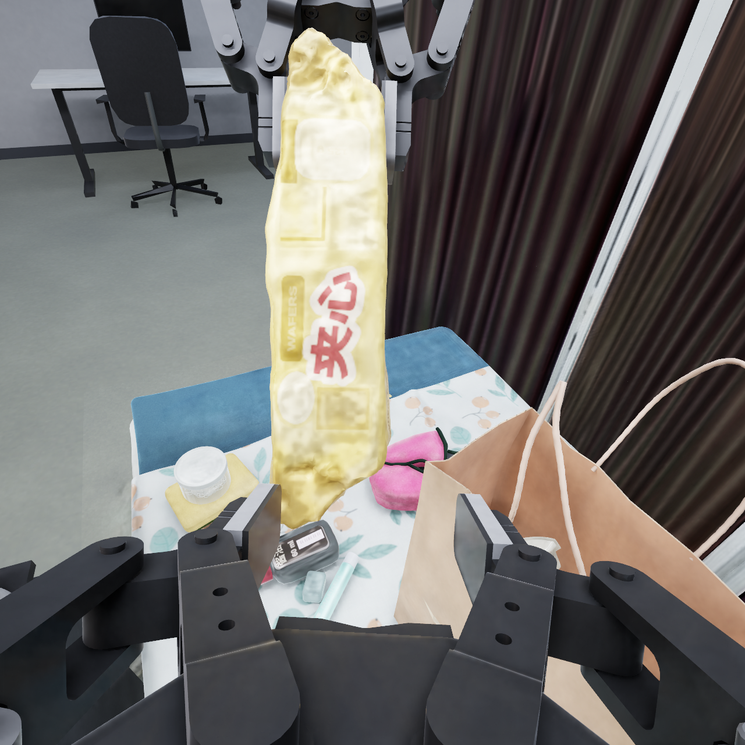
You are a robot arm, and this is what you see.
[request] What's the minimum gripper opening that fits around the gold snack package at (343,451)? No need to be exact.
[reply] Approximately 5 cm
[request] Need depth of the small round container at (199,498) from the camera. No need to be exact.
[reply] Approximately 53 cm
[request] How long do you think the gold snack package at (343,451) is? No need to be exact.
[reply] Approximately 19 cm
